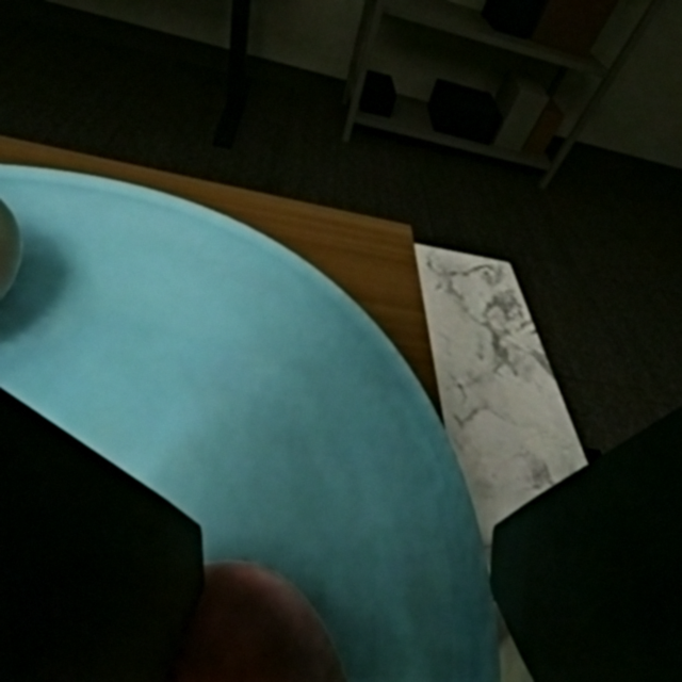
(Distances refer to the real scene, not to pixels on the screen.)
From the spot at (646, 519) to the spot at (517, 248) it is 197 cm.
From the camera's viewpoint, the farther of the spot at (362, 517) and the spot at (333, 388) is the spot at (333, 388).
The camera is separated from the spot at (646, 519) by 4 cm.
The distance of the spot at (469, 661) from the spot at (362, 517) is about 4 cm.
The distance from the camera to the spot at (330, 557) is 12 cm.
The spot at (469, 661) is at a depth of 10 cm.
